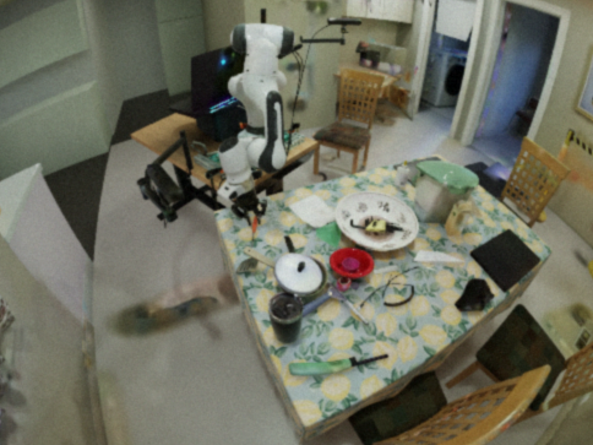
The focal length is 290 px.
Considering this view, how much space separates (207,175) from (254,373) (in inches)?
40.54

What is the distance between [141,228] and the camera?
2200 mm

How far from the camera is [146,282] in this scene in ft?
5.930

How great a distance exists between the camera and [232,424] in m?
1.180

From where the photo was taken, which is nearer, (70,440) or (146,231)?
(70,440)

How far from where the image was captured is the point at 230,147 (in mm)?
860

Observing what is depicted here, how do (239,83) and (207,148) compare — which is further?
(207,148)

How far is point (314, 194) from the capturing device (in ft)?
4.284

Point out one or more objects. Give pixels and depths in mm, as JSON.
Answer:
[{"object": "green handled utensil", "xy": [331, 365], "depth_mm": 722}, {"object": "green lidded container", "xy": [451, 178], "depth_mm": 1016}, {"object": "large white patterned bowl", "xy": [358, 201], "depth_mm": 1207}, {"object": "chair", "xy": [398, 418], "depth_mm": 847}]

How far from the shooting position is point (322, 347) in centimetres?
78.6

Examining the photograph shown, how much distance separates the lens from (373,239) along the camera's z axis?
42.85 inches

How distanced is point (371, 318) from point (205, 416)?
1.033 meters

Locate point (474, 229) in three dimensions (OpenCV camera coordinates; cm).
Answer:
(80.1, 3.2, 114.5)

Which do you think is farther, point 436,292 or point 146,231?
point 146,231

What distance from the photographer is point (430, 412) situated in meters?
0.855

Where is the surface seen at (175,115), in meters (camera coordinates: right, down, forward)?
(-0.872, -0.773, 1.895)

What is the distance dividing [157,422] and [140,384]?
0.247 m

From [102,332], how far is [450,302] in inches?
75.69
